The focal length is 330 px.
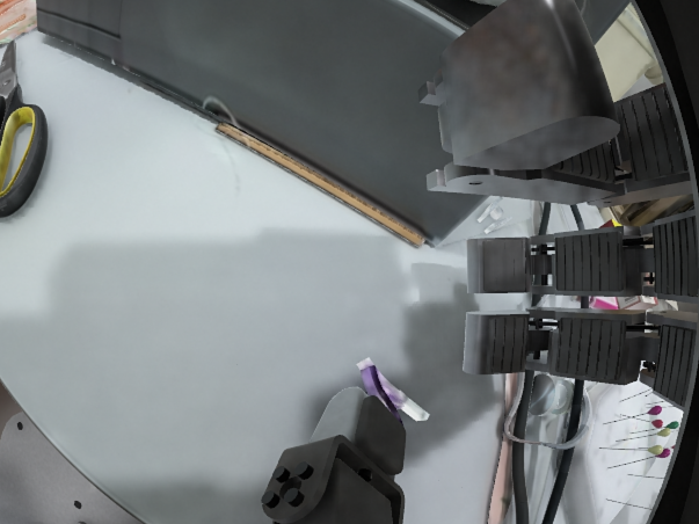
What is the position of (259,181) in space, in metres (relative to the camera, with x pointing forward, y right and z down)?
(0.150, -0.044, -0.039)

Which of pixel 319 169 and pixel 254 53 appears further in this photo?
pixel 319 169

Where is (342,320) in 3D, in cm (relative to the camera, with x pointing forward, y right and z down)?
(13.2, -0.3, 2.4)

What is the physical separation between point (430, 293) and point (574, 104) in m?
0.131

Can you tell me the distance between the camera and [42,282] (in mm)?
90

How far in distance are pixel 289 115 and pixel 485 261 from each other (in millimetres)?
108

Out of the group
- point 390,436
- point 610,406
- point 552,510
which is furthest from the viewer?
point 610,406

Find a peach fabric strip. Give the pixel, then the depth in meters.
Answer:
(495,508), 0.108 meters

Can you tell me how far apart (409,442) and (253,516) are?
0.220 ft

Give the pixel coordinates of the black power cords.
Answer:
[521, 508]

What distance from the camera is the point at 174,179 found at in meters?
0.134

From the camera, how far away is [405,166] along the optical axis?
140 mm

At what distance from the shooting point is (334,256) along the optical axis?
0.145 metres

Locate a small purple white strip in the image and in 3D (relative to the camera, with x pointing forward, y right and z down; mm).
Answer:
(390, 395), at (115, 15, 51)

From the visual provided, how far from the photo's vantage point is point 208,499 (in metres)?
0.082

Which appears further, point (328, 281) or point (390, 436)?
point (328, 281)

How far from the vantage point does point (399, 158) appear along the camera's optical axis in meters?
0.138

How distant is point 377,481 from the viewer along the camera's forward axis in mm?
72

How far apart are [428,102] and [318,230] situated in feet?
0.299

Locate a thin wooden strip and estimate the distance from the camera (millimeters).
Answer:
(224,126), 157 millimeters

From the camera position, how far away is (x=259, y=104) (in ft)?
0.459
